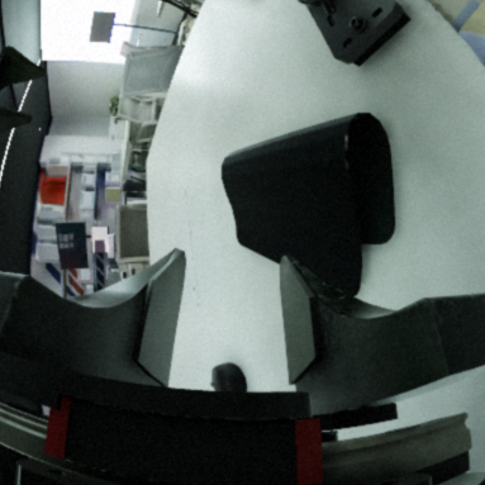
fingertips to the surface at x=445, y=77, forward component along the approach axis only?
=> Something like 8.2 cm.
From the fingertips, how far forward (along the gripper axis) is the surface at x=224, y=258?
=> Roughly 16.6 cm ahead of the tips.
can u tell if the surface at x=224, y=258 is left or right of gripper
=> Looks like left.
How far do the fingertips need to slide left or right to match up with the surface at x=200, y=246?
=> 8.5 cm left, roughly.
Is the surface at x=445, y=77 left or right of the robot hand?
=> right
